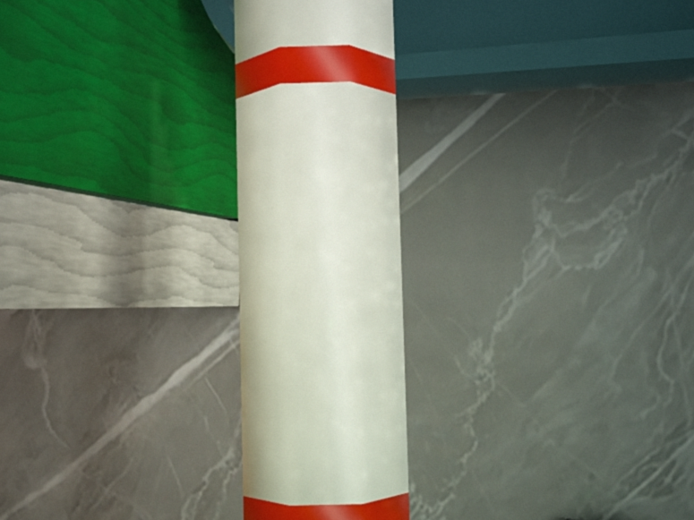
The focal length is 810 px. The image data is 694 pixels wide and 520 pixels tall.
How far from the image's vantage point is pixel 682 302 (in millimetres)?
236

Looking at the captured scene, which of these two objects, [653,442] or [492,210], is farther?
[492,210]

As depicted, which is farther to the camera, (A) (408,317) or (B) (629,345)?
(A) (408,317)

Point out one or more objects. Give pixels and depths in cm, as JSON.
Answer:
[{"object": "white rod", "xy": [302, 290], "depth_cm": 8.4}]

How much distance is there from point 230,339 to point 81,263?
97 millimetres

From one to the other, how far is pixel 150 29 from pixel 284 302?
16.7 centimetres

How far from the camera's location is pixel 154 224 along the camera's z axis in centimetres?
23.0

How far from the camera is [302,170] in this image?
0.09 metres

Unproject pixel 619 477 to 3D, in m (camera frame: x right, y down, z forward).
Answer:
(0.080, 0.064, 0.240)

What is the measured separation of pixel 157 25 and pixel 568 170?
0.425 ft

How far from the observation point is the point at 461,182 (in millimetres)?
262

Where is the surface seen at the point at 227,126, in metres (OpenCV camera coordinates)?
(-0.040, -0.044, 0.267)

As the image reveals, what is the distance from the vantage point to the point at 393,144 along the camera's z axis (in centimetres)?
9.0

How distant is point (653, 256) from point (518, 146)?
0.171ft

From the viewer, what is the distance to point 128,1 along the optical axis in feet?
0.71

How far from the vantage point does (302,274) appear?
3.31 inches

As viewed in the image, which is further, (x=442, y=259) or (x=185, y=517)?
(x=185, y=517)

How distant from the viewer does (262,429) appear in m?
0.09
